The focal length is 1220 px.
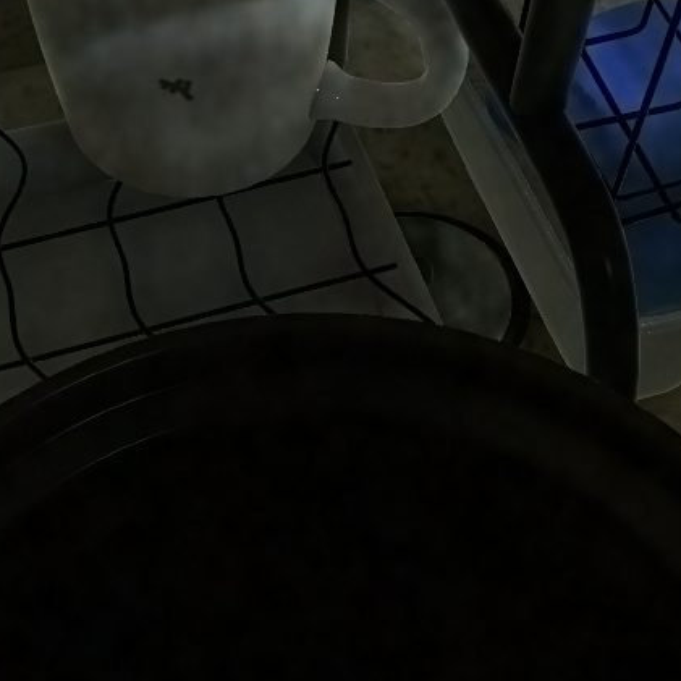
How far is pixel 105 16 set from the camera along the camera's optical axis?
0.342 m

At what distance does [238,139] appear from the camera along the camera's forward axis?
0.386 m

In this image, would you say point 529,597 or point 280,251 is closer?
point 529,597

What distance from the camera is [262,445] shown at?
4.00 inches

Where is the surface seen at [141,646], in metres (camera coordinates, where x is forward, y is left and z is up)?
(0.126, 0.021, -0.032)

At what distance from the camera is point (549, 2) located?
28.9cm

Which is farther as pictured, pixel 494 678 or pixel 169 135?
pixel 169 135

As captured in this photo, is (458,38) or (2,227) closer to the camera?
(458,38)

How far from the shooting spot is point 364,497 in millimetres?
109

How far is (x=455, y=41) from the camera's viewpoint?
374mm

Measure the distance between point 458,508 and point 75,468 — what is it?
3.4 centimetres

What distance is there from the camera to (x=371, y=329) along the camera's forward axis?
97 millimetres

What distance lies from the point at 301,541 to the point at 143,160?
291mm

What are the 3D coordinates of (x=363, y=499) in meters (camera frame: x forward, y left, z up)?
(0.109, -0.002, -0.014)

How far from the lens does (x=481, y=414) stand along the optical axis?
0.098 m

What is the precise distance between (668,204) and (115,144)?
170 mm

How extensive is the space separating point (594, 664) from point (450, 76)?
0.294 metres
